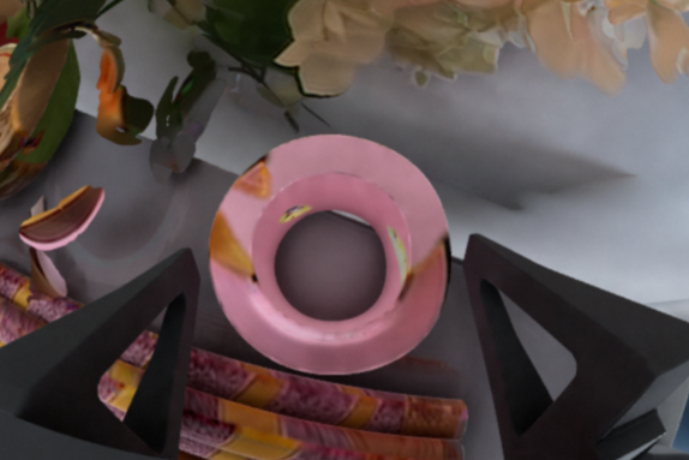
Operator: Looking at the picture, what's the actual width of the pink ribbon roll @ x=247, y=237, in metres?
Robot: It measures about 0.072 metres.
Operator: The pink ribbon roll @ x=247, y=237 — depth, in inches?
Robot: It's 4.2 inches away.
